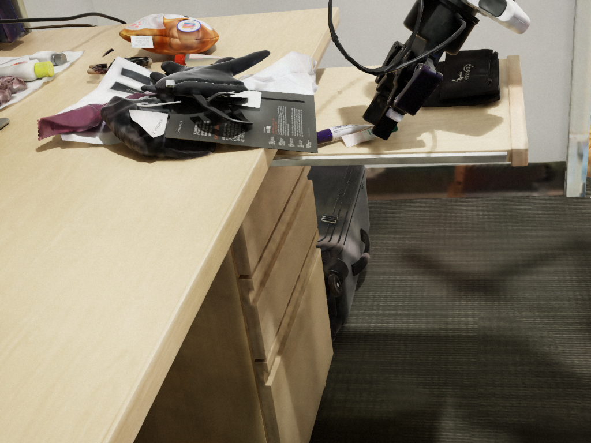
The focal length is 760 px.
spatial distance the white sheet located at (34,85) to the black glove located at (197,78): 36 centimeters
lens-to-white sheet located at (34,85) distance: 108 centimeters
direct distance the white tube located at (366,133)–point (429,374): 79 centimeters
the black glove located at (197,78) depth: 84 centimeters
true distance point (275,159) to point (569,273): 114 centimeters
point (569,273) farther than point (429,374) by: 25 centimeters
